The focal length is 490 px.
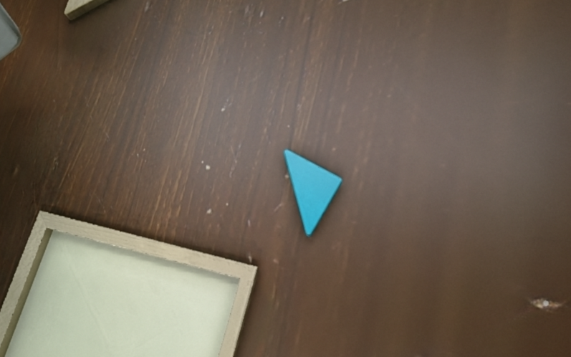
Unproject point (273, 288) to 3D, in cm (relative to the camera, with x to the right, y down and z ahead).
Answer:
(-0.8, 7.5, 32.8)

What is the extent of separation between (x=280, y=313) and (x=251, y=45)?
20.3cm

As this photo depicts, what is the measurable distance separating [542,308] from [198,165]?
0.254 metres

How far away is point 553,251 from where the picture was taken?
0.324 m

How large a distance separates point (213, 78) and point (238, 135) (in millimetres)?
51

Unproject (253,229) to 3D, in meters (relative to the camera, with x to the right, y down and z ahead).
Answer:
(-0.022, 0.036, 0.340)

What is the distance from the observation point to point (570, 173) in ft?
1.110

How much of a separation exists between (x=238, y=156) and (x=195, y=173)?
3.3cm

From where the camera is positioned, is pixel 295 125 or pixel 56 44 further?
pixel 56 44

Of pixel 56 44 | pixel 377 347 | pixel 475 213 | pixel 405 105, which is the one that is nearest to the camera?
pixel 377 347

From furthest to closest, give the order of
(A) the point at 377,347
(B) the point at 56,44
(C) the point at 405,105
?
(B) the point at 56,44 → (C) the point at 405,105 → (A) the point at 377,347

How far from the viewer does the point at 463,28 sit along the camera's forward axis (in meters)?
0.374

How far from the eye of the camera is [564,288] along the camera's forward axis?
317 mm

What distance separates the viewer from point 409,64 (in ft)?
1.209

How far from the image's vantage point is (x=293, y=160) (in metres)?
0.343

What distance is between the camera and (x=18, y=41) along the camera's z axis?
0.249 meters

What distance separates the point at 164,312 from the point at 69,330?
0.064m

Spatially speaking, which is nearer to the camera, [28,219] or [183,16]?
[28,219]

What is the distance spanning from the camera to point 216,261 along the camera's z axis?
12.71 inches

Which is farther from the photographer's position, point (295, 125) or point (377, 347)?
point (295, 125)

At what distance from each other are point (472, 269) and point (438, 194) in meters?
0.056

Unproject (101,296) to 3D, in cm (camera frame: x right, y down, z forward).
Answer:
(-12.5, 8.0, 33.0)

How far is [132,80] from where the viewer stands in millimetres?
377
